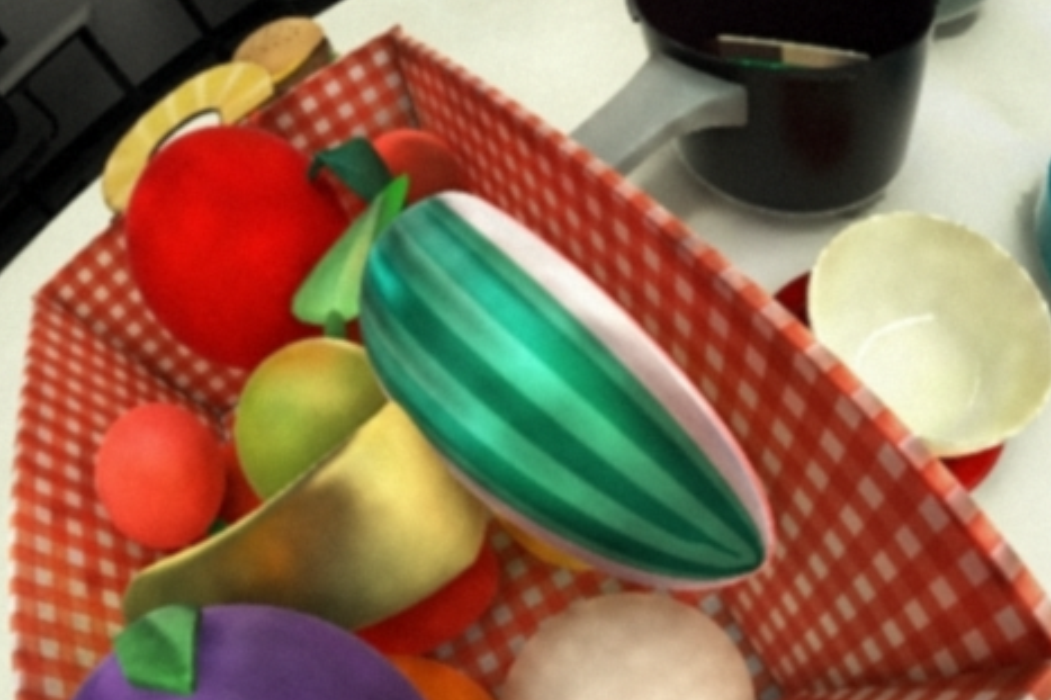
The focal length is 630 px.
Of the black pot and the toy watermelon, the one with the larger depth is the black pot.
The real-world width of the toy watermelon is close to 0.039 m.
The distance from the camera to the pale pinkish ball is 0.107 m.
